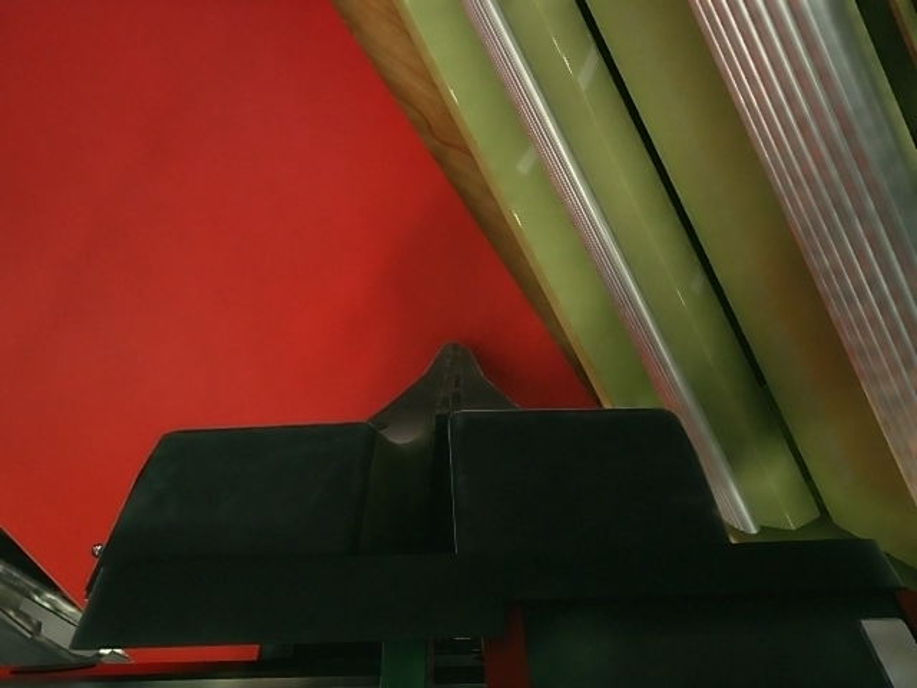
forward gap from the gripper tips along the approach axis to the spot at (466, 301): 2.0 cm
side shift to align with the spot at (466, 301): Right: 0.6 cm
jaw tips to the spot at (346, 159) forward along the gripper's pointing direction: 5.9 cm
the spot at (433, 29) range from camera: 14.6 cm
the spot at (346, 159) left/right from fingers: Left: 3.9 cm
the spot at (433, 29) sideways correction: Left: 0.5 cm
